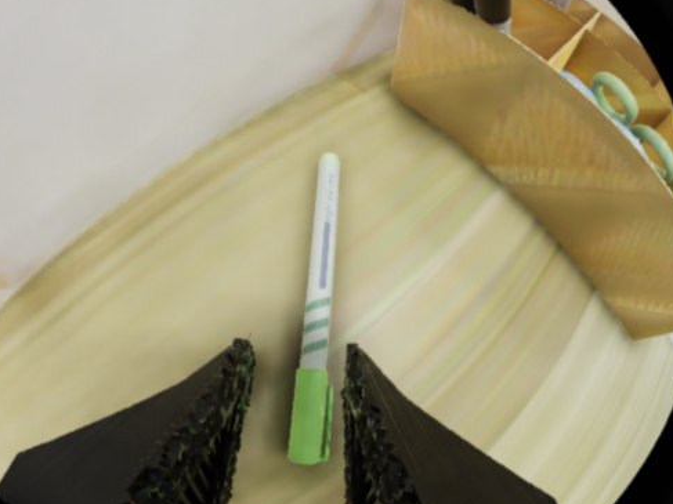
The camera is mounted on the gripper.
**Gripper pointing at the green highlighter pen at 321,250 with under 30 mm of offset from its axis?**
yes

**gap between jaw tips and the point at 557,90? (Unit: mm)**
149 mm

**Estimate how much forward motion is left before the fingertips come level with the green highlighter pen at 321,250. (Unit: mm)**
47 mm

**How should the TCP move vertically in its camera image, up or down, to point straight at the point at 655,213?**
up

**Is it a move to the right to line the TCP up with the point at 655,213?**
yes

